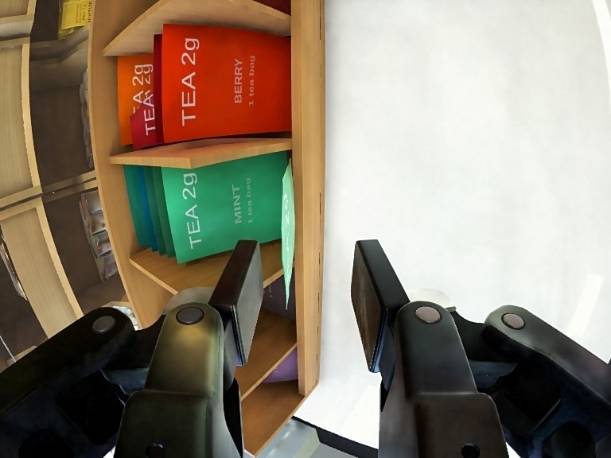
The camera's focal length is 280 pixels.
I'd like the distance from the camera to the tea bags at (192, 102). Write numbers in words. -> twelve centimetres
Point (298, 112) is how far from the camera? Write numbers in words. -> thirteen centimetres
Find the distance between point (153, 139) and the camera. Write numbers in words. -> fifteen centimetres
Checking: how far is the green tea bag at (287, 197) from my camera right now? Write numbers in words. -> twelve centimetres
